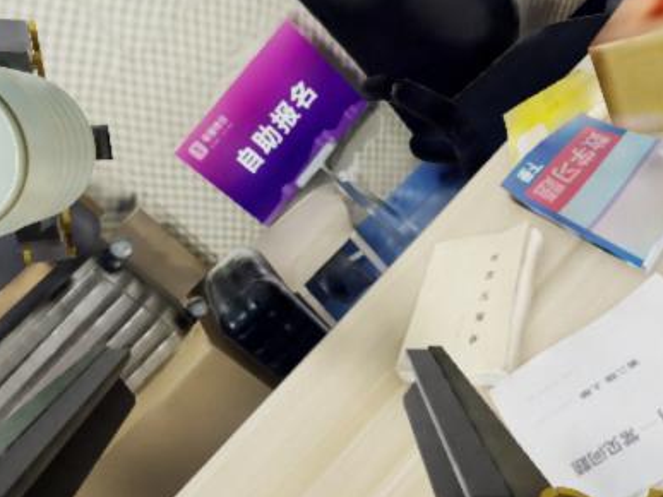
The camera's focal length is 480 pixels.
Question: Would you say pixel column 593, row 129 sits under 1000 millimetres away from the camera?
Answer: yes

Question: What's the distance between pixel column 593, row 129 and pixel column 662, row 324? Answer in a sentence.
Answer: Measured point to point, pixel column 593, row 129 and pixel column 662, row 324 are 295 millimetres apart.

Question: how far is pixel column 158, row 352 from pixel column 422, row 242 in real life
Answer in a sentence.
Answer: Between pixel column 422, row 242 and pixel column 158, row 352, the distance is 936 millimetres.

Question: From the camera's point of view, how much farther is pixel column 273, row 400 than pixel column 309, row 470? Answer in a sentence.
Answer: The depth gap between pixel column 309, row 470 and the farther pixel column 273, row 400 is 118 millimetres.

